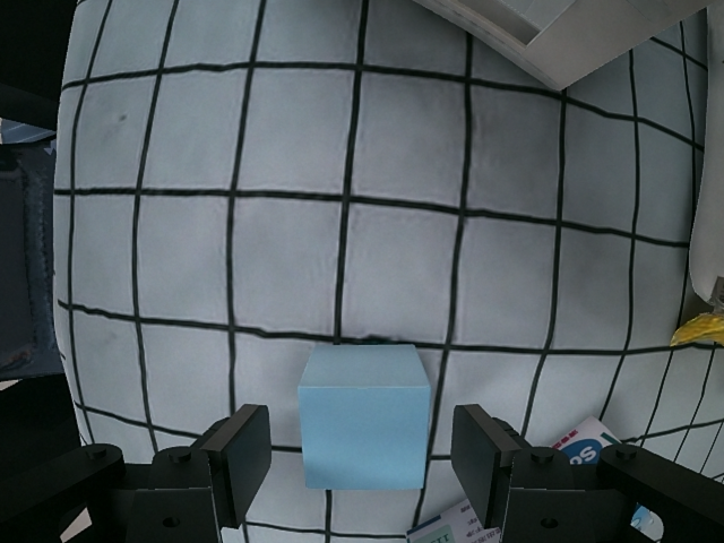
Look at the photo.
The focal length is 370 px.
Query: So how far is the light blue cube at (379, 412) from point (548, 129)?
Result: about 0.112 m
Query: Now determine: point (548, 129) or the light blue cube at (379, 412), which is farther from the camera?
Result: point (548, 129)
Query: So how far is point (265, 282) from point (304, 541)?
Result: about 0.123 m
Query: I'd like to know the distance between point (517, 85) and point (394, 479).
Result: about 0.137 m
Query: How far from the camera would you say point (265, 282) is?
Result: about 0.124 m
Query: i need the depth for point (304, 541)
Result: about 0.140 m
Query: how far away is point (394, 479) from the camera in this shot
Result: about 0.096 m
